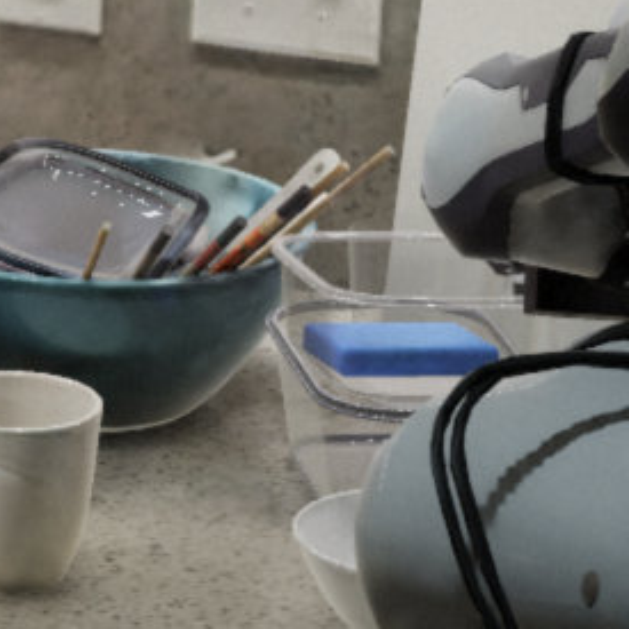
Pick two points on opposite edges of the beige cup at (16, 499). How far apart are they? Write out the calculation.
Real span: about 12.1 cm
Edges: (16, 371), (16, 591)
Apparent span = 591 - 371 = 220 px
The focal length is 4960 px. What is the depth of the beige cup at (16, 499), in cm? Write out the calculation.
Depth = focal length * real span / apparent span = 4960 * 12.1 / 220 = 272.8 cm
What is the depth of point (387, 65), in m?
3.033
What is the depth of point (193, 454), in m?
2.801
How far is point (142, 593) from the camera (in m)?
2.595
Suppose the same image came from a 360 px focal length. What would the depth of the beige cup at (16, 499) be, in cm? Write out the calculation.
Depth = focal length * real span / apparent span = 360 * 12.1 / 220 = 19.8 cm
